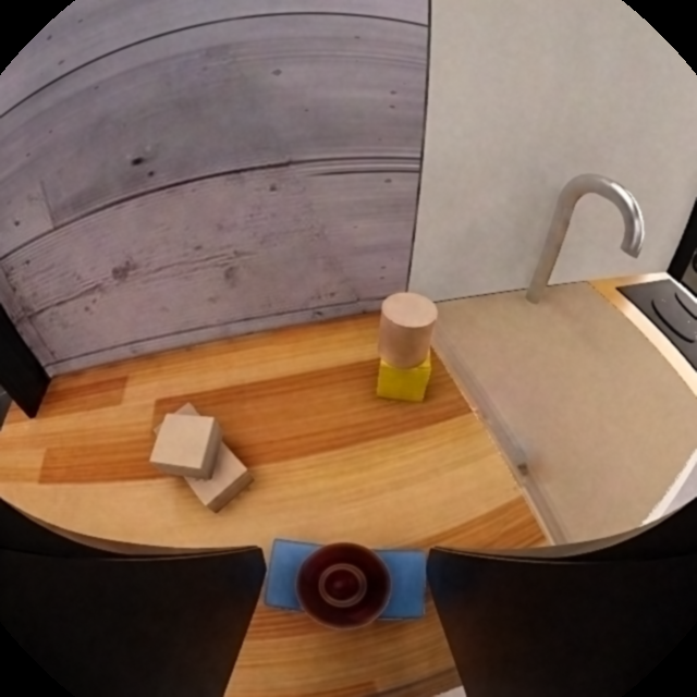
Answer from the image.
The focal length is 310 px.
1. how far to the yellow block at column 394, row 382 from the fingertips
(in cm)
about 10 cm
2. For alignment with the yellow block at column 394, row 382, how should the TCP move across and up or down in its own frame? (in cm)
right 3 cm, up 3 cm
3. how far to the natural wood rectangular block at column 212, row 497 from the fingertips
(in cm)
about 7 cm
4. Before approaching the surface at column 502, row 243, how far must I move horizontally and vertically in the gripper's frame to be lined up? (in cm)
right 13 cm, up 13 cm
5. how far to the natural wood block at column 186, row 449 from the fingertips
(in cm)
about 9 cm
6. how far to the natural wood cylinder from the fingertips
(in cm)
about 11 cm
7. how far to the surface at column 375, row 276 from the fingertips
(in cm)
about 18 cm
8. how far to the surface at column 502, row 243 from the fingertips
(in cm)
about 25 cm
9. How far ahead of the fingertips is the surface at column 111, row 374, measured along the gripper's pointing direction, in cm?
about 12 cm
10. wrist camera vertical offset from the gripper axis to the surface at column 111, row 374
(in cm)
up 3 cm
